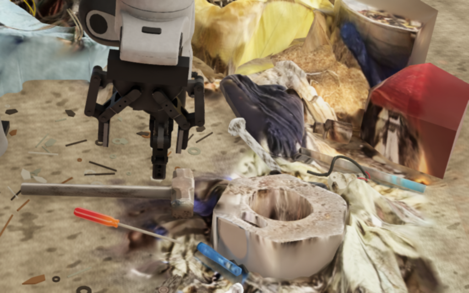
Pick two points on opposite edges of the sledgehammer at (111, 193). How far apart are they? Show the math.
Real span ≈ 29.5 cm
Opposite edges: (21, 193), (194, 193)
Apparent span = 194 - 21 = 173 px
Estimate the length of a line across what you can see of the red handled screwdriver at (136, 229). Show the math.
Real span ≈ 19.2 cm
Opposite edges: (74, 210), (182, 243)
Apparent span = sqrt((182 - 74)^2 + (243 - 210)^2) = 113 px
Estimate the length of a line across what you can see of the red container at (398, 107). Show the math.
Real span ≈ 19.9 cm
Opposite edges: (367, 97), (460, 129)
Apparent span = sqrt((460 - 367)^2 + (129 - 97)^2) = 98 px
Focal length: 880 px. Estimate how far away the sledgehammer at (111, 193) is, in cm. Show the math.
Depth = focal length * real span / apparent span = 880 * 29.5 / 173 = 150.1 cm
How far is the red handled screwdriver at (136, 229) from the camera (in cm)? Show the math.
Depth = focal length * real span / apparent span = 880 * 19.2 / 113 = 149.5 cm
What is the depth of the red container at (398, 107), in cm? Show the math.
Depth = focal length * real span / apparent span = 880 * 19.9 / 98 = 178.7 cm
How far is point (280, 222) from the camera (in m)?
1.41
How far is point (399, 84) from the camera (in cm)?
175.8
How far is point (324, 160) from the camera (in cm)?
172.0
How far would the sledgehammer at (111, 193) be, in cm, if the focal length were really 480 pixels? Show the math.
Depth = focal length * real span / apparent span = 480 * 29.5 / 173 = 81.8 cm
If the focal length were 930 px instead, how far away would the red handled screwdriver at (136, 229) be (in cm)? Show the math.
Depth = focal length * real span / apparent span = 930 * 19.2 / 113 = 158.0 cm
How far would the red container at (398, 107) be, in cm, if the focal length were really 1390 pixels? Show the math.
Depth = focal length * real span / apparent span = 1390 * 19.9 / 98 = 282.3 cm
